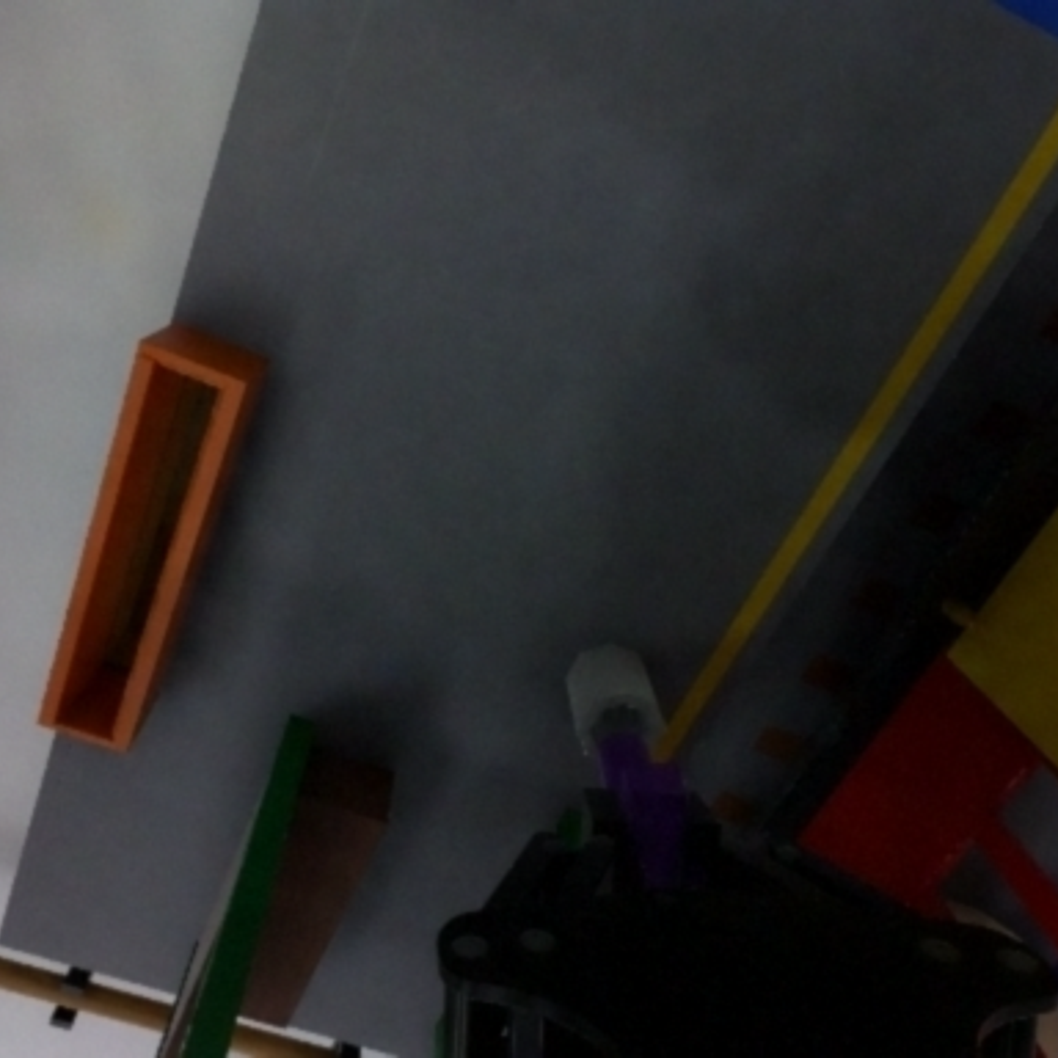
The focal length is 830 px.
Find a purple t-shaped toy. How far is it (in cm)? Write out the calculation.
Location: (651, 786)
Endpoints: (620, 805), (683, 780)
Size in pixels = √((683 - 620)² + (805 - 780)²) = 68 px
True size ≈ 1.4 cm
Distance from the camera = focal length × true size / size in pixels = 830 × 1.4 / 68 = 17.1 cm
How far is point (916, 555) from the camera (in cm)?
26.7
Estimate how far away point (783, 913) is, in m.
0.133
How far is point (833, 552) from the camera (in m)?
0.267
